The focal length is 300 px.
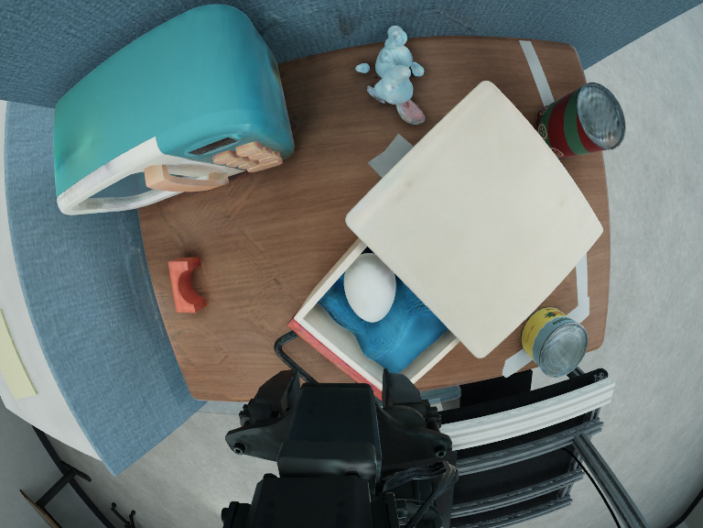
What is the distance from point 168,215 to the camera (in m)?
0.32

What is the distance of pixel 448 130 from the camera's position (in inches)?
7.13

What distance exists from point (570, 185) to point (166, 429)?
581mm

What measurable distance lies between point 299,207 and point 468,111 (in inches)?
7.38

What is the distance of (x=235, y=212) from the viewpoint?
0.31 m

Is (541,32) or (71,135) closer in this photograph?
(71,135)

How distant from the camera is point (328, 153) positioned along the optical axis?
289 millimetres

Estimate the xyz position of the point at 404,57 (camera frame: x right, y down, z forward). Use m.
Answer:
(0.049, -0.193, 0.234)

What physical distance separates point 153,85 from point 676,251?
1802 mm

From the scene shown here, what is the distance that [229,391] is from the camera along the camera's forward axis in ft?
1.17

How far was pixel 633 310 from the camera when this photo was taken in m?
0.91

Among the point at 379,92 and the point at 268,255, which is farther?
the point at 268,255

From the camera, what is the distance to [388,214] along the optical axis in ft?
0.64

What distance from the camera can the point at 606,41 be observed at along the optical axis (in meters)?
0.20

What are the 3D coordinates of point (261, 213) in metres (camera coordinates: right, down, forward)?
(-0.095, -0.054, 0.307)

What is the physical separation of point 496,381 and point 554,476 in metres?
0.24

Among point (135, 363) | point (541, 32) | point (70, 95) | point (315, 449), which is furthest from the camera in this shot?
point (135, 363)
